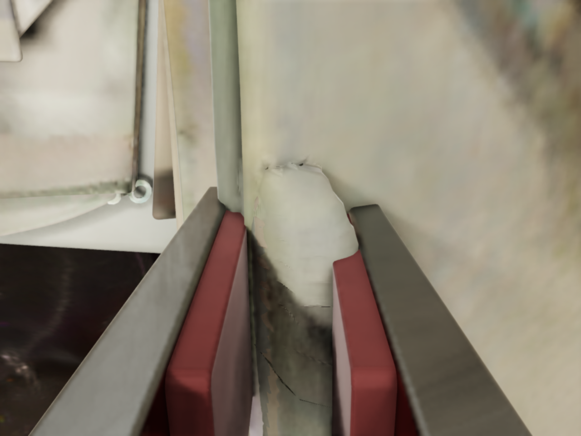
The spot at (64,106) nearer to the lens than the whitish ring at (148,191)? Answer in JSON.
Answer: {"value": true}
Compute the norm of the vector from the whitish ring at (148,191) to the spot at (411,215). Answer in centimetres. Round it. Answer in JSON.
Answer: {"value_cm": 24}
Let me know the depth of the spot at (490,386). Answer in centimetres. Round it. Answer in JSON.
Answer: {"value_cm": 3}
The spot at (137,110) or the spot at (492,280): which one is nearer the camera? Answer in JSON.
Answer: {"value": "spot at (492,280)"}
From the camera, how far is the spot at (411,215)? Answer in centimetres. Round it. Answer in JSON.
Answer: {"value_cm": 7}
Do you think the spot at (118,266) or the spot at (507,303) is closer to the camera? Answer in JSON.
Answer: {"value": "spot at (507,303)"}
